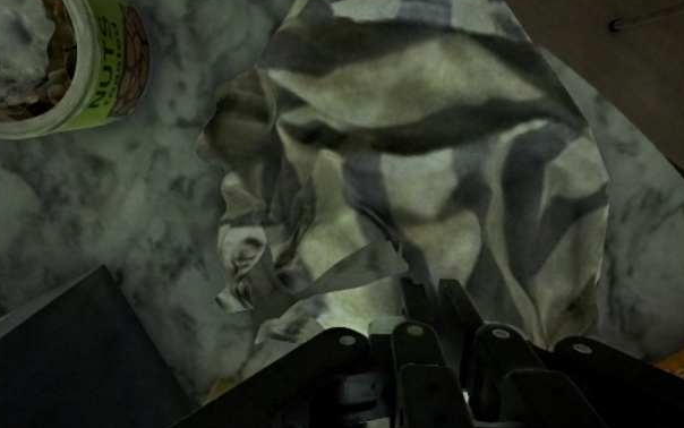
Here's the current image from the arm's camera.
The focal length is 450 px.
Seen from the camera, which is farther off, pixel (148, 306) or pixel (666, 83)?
pixel (666, 83)

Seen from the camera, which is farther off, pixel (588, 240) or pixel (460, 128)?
pixel (588, 240)

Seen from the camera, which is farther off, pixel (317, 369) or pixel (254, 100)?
pixel (254, 100)

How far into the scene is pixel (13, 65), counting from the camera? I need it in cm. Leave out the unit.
20.1

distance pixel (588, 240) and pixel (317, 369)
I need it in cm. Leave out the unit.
18.4

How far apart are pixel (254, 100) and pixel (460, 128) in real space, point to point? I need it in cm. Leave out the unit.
10.8

